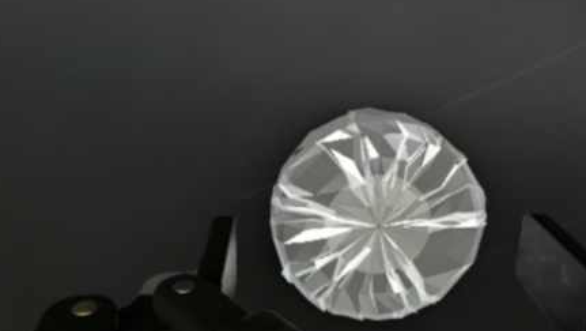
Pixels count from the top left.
How far away from the viewer does the point at (x=215, y=45) sit? Tell me briefly.
Answer: 175 mm from the camera.
Determine whether the point at (x=293, y=143) is located at a distance greater than 300 mm from the camera. Write 1 for yes and 0 for no.
Answer: 0
How far is the point at (x=418, y=79) from me, looking through this camera? Tell me briefly.
Answer: Looks like 180 mm.
